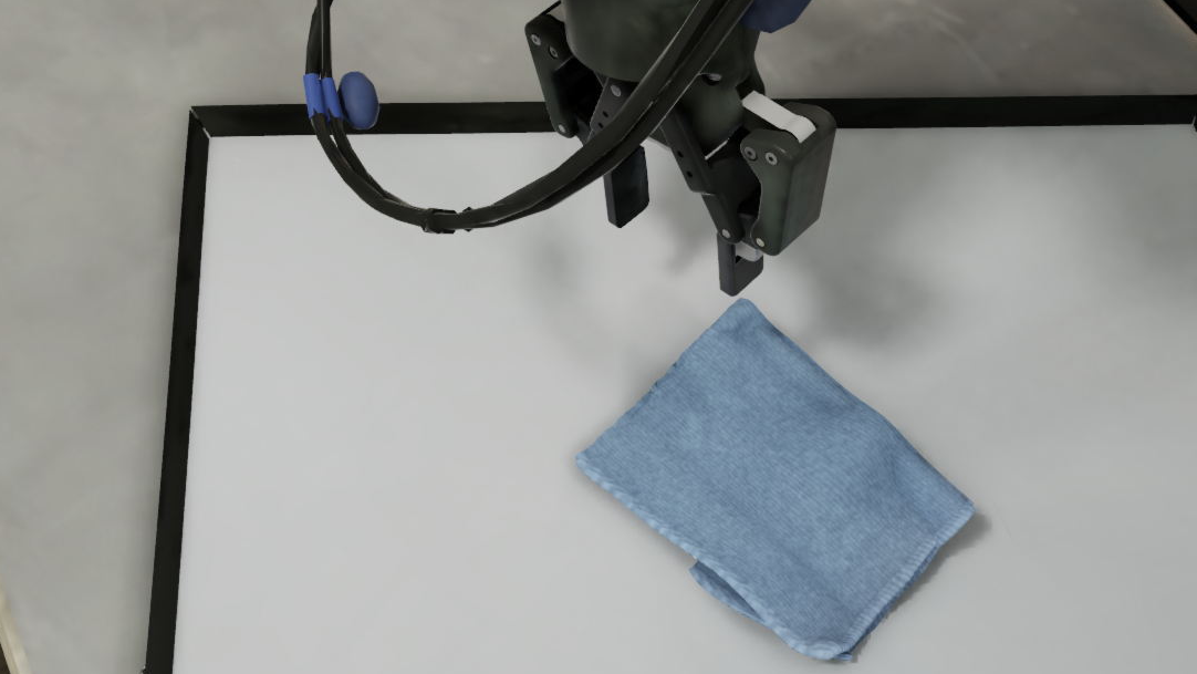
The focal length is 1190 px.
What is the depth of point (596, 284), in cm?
61.5
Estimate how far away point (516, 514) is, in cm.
55.7
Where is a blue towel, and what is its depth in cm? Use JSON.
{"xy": [838, 520], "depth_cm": 53.5}
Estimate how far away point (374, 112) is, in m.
0.442
